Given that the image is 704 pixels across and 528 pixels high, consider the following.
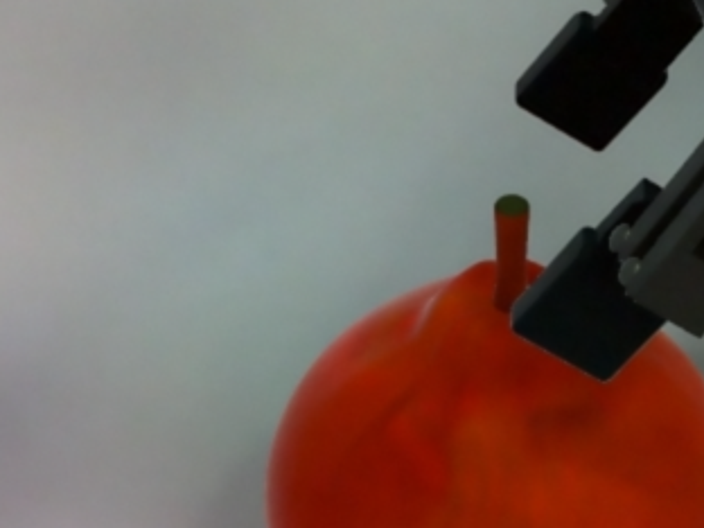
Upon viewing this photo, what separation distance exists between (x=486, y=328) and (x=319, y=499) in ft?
0.131

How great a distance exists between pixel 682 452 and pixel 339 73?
0.717ft

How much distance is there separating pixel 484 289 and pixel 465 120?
0.182m

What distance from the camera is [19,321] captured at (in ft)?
1.953

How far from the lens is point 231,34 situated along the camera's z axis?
679 mm

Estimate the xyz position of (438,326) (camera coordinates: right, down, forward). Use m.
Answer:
(0.014, 0.010, 0.464)

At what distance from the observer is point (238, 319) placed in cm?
59.2

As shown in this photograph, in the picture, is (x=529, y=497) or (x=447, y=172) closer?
(x=529, y=497)

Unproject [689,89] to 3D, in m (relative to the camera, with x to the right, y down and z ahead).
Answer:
(0.078, -0.041, 0.652)

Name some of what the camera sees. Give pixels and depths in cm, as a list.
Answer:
- round red fruit (538, 490): 45.4 cm

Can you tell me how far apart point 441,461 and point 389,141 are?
0.194m

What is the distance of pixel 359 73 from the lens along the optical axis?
66.3 centimetres

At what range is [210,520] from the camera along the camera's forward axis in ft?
1.785

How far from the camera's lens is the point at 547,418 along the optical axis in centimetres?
45.7

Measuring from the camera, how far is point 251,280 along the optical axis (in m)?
0.602

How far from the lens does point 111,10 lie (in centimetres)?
69.0
